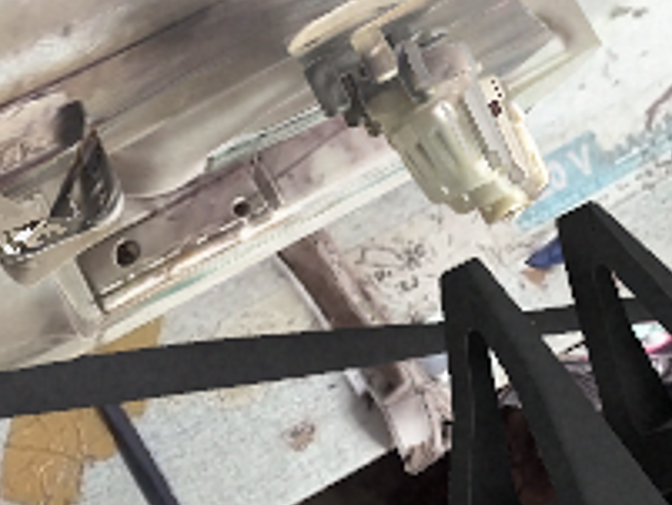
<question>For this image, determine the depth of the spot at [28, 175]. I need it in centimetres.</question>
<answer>44.3cm</answer>
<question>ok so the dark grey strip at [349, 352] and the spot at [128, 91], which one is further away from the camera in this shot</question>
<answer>The dark grey strip at [349, 352]</answer>
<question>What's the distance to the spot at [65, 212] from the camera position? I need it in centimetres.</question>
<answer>43.4cm</answer>
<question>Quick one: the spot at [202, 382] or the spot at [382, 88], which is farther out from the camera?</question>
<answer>The spot at [202, 382]</answer>
